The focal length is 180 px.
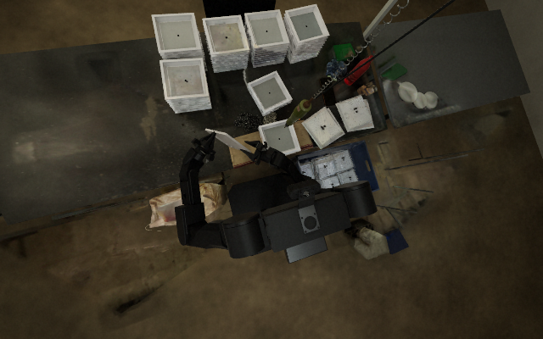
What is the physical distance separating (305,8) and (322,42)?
20.4 cm

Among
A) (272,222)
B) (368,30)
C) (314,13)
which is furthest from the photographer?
(368,30)

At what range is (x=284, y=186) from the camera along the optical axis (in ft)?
5.304

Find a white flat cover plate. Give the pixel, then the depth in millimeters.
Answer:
(234, 147), 1010 millimeters

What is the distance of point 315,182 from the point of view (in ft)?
1.749

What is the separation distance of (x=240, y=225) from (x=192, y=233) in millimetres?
357

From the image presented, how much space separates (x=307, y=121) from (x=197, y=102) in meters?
0.634

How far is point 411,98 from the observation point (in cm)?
135.1

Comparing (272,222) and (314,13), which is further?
(314,13)

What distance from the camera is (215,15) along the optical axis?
1007mm

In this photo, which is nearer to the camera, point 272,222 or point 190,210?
point 272,222

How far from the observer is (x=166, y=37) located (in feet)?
3.014

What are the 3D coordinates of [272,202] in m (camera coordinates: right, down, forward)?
(0.011, 0.282, 1.587)

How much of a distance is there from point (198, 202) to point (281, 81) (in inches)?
32.88

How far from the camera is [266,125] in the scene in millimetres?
1061

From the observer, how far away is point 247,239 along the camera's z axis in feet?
1.734

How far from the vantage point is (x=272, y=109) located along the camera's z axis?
1105mm

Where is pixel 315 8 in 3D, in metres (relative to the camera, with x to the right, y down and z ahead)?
(0.252, -0.931, 1.059)
